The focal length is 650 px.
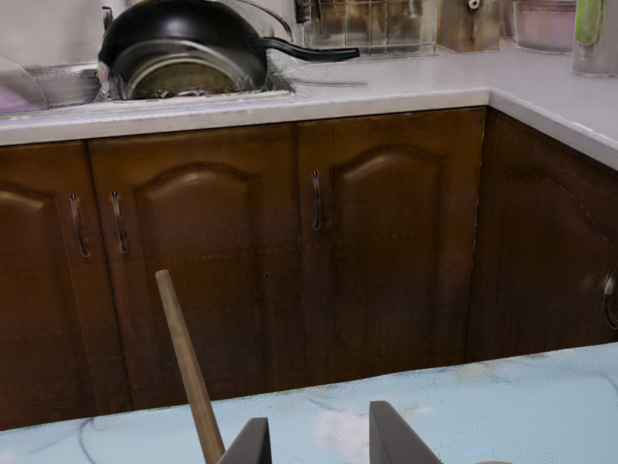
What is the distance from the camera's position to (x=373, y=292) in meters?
1.328

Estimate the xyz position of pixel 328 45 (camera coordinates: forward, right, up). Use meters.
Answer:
(1.489, 0.045, 0.426)

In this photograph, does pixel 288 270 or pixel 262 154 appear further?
pixel 288 270

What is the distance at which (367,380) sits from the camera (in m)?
0.511

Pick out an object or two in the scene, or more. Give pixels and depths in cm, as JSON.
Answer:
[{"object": "bamboo chopstick", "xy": [180, 333], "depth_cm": 18.5}]

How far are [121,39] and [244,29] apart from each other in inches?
8.86

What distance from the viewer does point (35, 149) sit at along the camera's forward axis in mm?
1085

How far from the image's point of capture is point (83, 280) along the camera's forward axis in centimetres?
119.4

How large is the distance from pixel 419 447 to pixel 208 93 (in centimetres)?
113.7

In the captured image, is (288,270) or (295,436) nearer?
(295,436)

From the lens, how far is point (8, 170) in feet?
3.576

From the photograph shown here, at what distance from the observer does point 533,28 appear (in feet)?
4.934

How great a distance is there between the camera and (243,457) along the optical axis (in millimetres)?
92

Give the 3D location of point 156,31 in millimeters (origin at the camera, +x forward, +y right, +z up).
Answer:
(1157, -271, 356)

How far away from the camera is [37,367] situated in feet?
4.088

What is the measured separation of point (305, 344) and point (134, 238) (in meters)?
0.416

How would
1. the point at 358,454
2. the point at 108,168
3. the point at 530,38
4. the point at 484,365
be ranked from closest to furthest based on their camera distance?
the point at 358,454 < the point at 484,365 < the point at 108,168 < the point at 530,38

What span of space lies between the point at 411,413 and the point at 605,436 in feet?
0.423
